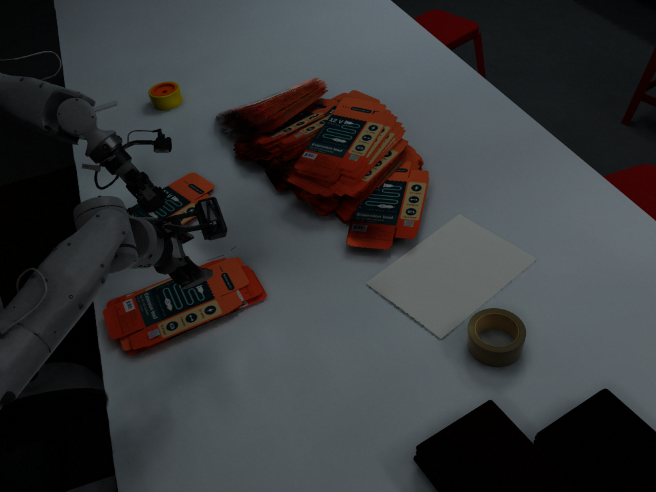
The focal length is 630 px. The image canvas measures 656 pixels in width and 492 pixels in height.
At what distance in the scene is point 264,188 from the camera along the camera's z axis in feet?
5.29

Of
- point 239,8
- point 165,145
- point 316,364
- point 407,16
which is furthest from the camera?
point 239,8

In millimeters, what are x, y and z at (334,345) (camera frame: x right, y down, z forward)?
(12, 193, 1231)

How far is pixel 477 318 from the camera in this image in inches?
46.62

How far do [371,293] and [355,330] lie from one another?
10.2cm

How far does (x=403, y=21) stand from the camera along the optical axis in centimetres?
222.1

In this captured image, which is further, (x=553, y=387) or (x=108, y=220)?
(x=553, y=387)

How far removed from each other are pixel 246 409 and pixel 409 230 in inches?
20.88

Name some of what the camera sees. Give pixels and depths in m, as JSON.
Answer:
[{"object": "white paper sheet", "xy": [427, 293], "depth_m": 1.301}, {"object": "flat orange box", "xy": [248, 289], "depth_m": 1.345}]

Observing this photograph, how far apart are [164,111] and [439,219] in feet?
3.15

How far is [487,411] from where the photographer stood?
3.392ft

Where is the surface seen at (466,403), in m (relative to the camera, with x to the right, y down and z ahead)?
(0.243, 0.275, 1.111)

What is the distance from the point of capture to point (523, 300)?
126.5cm

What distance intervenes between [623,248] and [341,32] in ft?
4.20

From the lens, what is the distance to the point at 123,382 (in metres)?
1.22

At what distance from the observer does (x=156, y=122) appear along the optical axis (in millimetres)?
1901

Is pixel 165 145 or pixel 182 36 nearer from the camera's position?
pixel 165 145

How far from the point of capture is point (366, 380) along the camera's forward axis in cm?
116.6
